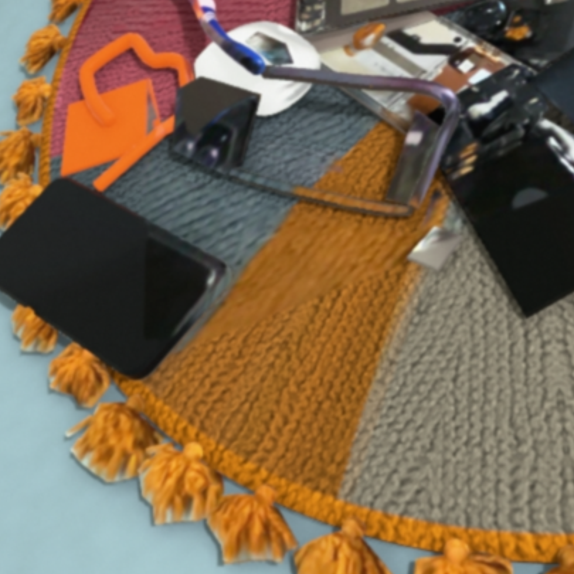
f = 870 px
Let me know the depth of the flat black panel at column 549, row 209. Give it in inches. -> 15.2
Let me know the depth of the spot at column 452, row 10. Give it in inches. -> 18.8
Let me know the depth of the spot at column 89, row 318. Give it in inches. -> 17.8
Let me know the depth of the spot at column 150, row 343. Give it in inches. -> 16.9
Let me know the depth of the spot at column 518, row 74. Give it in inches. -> 16.8
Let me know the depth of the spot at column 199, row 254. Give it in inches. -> 17.6
